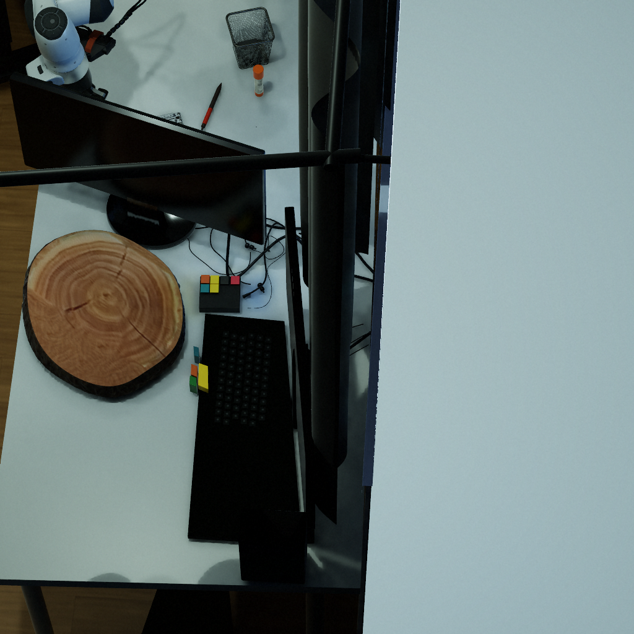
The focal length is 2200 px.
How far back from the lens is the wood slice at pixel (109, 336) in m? It's 4.7 metres away.
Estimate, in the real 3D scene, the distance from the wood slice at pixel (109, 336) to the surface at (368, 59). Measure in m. I get 1.0 metres.
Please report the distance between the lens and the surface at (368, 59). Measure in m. It's about 4.1 metres away.
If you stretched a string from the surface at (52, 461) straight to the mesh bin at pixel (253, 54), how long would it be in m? About 1.1 metres, straight-line.
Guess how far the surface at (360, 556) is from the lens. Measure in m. I'd say 4.5 metres.
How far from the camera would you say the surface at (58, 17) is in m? Its depth is about 4.6 metres.
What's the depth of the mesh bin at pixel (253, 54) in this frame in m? 5.1 metres from the camera.
